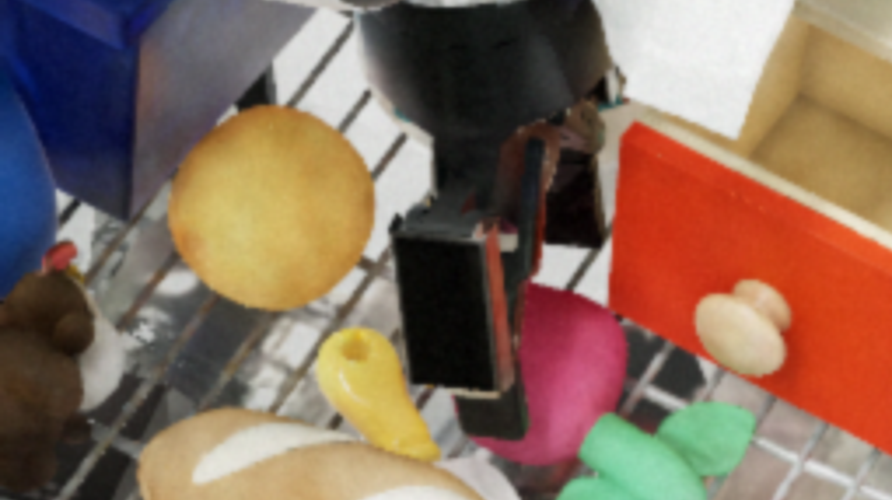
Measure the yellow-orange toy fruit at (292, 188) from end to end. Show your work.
Physical size ≈ 6.6 cm
Endpoints: (202, 279), (345, 136)
Size in pixels = √((345 − 202)² + (279 − 136)²) = 202 px
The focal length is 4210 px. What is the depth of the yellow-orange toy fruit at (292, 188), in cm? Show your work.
Distance = focal length × physical size ÷ size in pixels = 4210 × 6.6 ÷ 202 = 137.6 cm
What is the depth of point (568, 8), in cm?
124.0
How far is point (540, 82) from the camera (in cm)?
125.0
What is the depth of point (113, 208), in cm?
140.4
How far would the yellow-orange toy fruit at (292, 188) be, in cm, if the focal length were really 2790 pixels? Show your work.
Distance = focal length × physical size ÷ size in pixels = 2790 × 6.6 ÷ 202 = 91.2 cm
